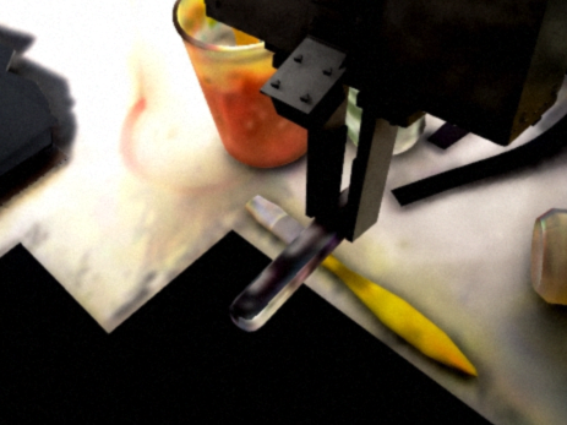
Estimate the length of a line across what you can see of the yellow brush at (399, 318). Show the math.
Real size ≈ 2.1 cm
Endpoints: (391, 329), (410, 306)
Apparent size = √((410 − 391)² + (329 − 306)²) = 30 px
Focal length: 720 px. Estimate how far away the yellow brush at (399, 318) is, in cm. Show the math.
Depth = focal length × real size ÷ apparent size = 720 × 2.1 ÷ 30 = 50.4 cm
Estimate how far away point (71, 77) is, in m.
0.75
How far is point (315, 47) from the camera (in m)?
0.32
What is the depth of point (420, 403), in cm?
45.0
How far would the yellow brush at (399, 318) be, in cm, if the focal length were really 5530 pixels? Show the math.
Depth = focal length × real size ÷ apparent size = 5530 × 2.1 ÷ 30 = 387.1 cm
